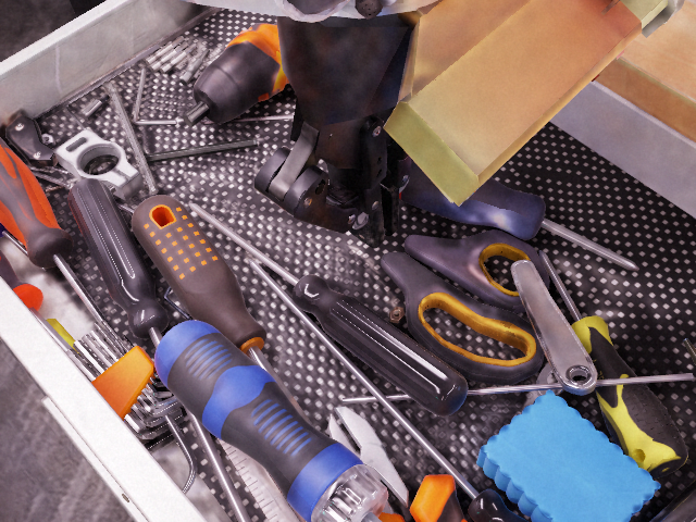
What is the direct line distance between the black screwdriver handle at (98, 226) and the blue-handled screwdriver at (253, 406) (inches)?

~5.8 in

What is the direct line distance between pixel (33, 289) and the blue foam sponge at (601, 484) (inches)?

~11.7 in

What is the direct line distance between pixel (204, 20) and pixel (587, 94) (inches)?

~11.5 in

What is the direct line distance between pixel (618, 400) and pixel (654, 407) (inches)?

~0.6 in

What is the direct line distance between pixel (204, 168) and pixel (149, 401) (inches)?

~6.2 in

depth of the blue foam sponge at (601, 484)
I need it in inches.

~14.3 in

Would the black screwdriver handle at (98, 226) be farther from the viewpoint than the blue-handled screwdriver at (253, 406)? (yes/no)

Yes

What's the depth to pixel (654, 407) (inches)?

~15.0 in

